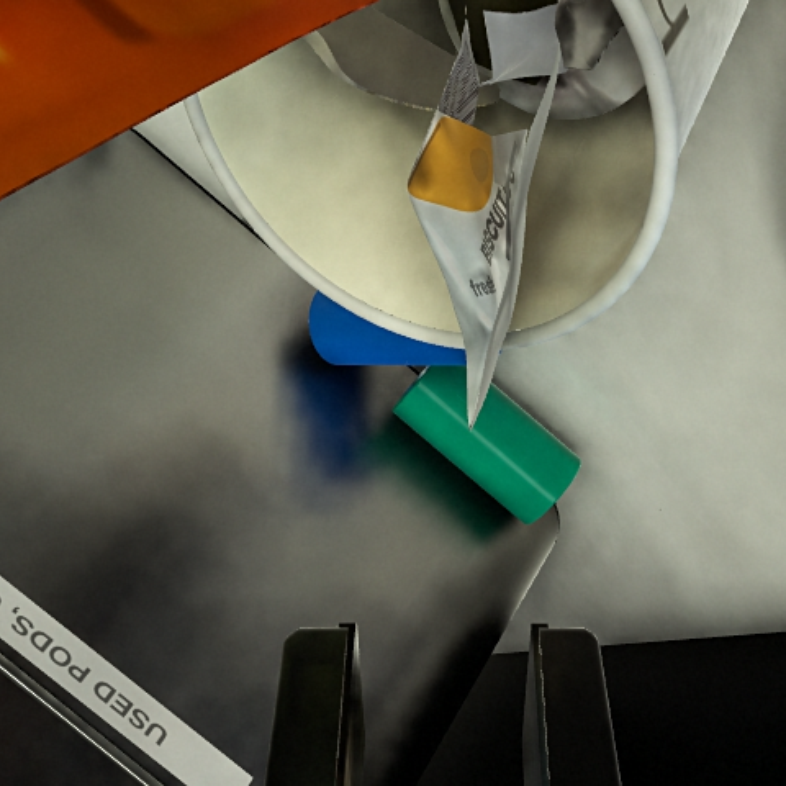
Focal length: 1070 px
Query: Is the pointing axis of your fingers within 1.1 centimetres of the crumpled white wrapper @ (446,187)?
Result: no
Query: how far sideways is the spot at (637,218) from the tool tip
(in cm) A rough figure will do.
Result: right 3 centimetres
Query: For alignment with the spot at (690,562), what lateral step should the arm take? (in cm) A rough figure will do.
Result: right 9 centimetres
